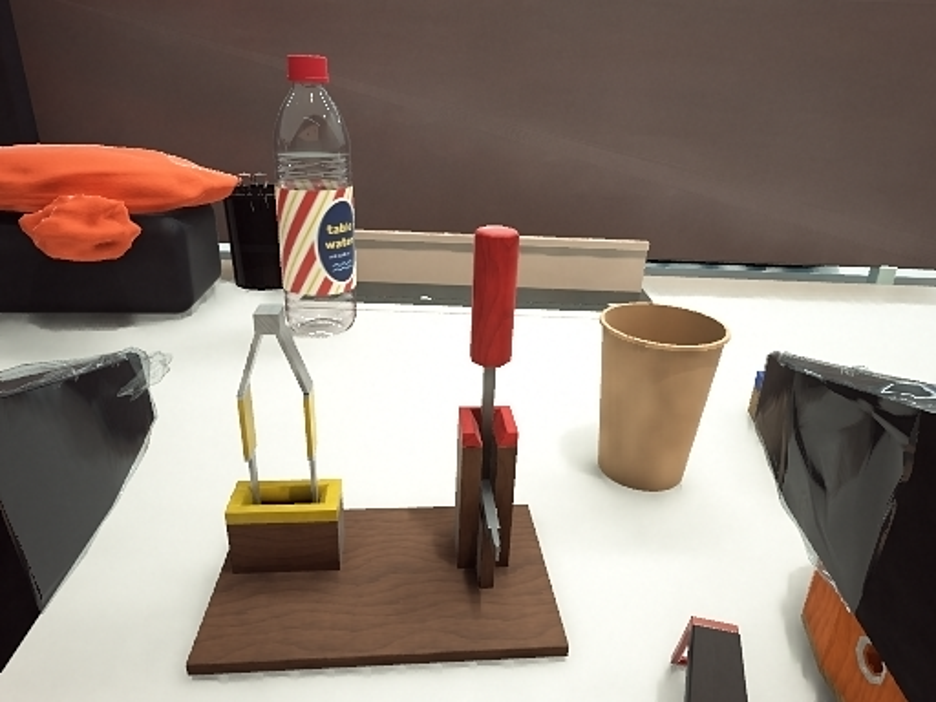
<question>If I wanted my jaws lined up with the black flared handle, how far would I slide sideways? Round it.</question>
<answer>right: 9 centimeters</answer>
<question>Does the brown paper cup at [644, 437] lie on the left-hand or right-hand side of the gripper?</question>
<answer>right</answer>
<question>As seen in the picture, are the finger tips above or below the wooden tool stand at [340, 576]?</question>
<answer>above</answer>
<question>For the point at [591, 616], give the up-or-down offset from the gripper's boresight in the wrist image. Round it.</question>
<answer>down: 17 centimeters</answer>
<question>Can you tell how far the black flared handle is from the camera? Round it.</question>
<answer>22 centimeters</answer>
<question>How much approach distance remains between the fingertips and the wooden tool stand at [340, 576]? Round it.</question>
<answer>15 centimeters</answer>
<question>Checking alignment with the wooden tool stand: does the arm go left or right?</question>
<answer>left</answer>
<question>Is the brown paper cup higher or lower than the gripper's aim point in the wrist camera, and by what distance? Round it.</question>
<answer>down: 13 centimeters</answer>
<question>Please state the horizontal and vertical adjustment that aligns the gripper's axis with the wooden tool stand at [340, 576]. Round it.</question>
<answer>left: 6 centimeters / down: 16 centimeters</answer>
